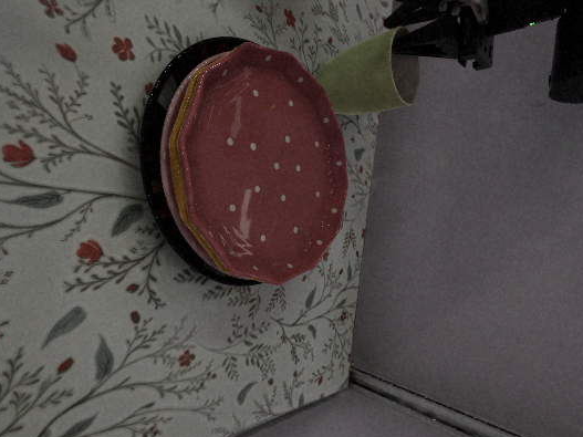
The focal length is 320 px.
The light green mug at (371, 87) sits 13.8 in from the camera.
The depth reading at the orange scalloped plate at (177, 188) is 8.3 in.
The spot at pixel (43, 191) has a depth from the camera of 7.7 in.
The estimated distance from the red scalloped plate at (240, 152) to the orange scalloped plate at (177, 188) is 2.6 in.
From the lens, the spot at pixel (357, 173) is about 19.3 in away.
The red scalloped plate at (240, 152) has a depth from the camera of 10.0 in.
